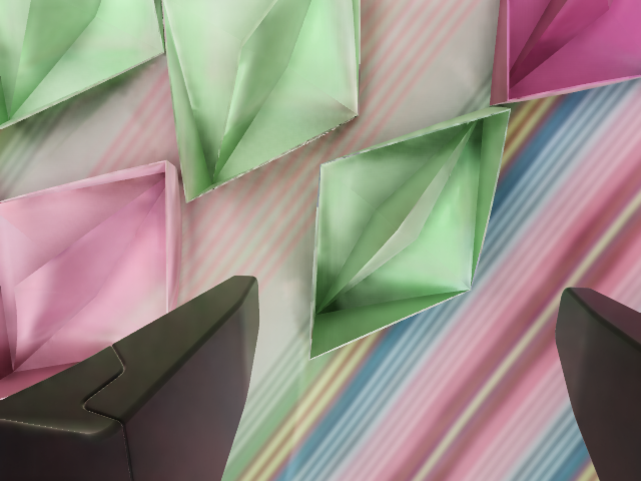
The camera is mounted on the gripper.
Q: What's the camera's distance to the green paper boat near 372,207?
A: That's 15.0 cm.
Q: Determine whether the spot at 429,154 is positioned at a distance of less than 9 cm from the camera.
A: nope
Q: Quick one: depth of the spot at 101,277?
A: Estimated at 14.8 cm.
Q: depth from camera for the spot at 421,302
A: Depth: 15.0 cm.
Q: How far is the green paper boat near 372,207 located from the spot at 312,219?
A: Approximately 1.5 cm.
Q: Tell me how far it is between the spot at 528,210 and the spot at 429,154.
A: approx 2.8 cm
